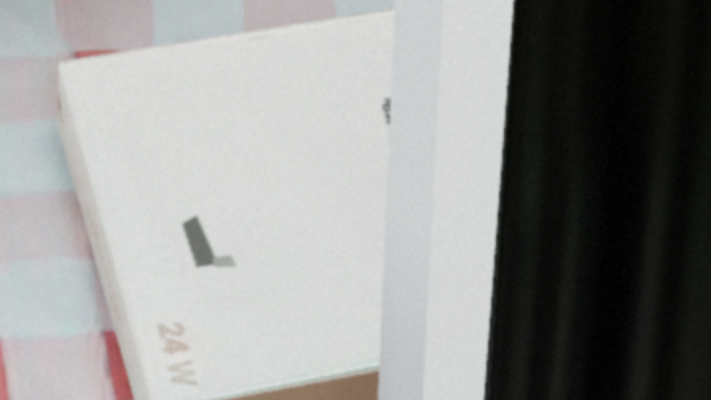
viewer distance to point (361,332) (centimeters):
235
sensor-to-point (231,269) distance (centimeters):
237
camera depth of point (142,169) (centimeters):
241
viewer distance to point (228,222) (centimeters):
239
